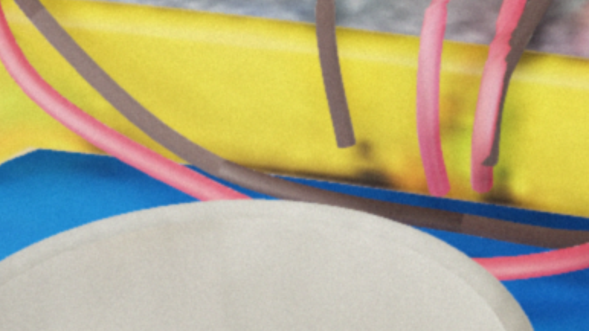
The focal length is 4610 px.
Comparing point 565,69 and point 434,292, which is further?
point 565,69

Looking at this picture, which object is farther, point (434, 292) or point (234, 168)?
point (234, 168)

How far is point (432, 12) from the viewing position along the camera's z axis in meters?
0.709

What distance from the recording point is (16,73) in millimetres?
727

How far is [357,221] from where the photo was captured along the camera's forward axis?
1.860 feet

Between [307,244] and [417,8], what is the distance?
166 mm

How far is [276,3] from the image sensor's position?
2.412 feet

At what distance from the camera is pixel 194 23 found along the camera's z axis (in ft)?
2.388

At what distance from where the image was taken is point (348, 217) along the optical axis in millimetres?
568

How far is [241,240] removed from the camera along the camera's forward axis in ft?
1.879

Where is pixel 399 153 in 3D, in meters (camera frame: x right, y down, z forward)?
(0.017, -0.002, 0.729)

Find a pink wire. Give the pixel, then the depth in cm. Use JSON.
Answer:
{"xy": [431, 58], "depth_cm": 70.7}

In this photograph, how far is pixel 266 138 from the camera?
73.5 cm

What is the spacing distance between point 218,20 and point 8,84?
0.038 meters

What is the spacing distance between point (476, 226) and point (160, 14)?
0.204 feet

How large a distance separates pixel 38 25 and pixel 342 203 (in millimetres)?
57

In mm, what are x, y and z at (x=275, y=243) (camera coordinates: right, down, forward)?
(-2, 10, 572)
